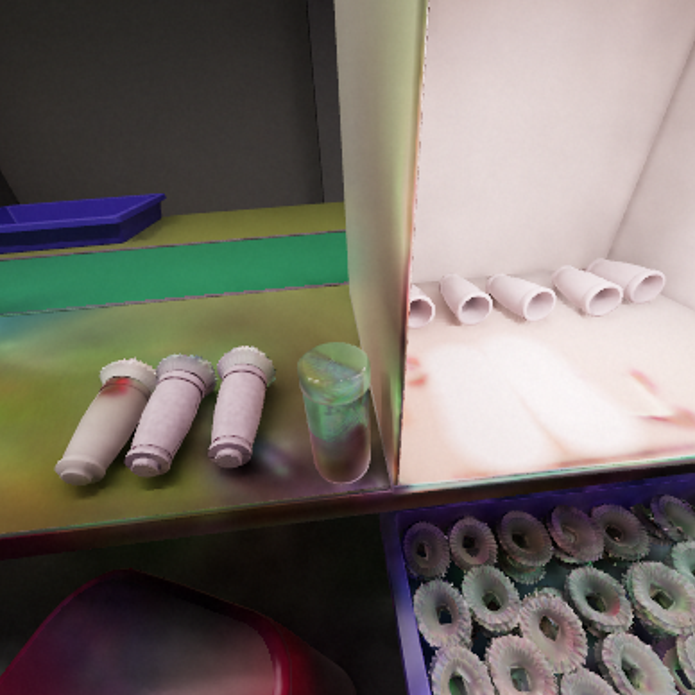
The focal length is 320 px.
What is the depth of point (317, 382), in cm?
22.1
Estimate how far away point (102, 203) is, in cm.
123.2
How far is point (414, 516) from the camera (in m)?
0.451
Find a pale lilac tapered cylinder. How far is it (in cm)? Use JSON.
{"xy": [174, 396], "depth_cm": 32.8}
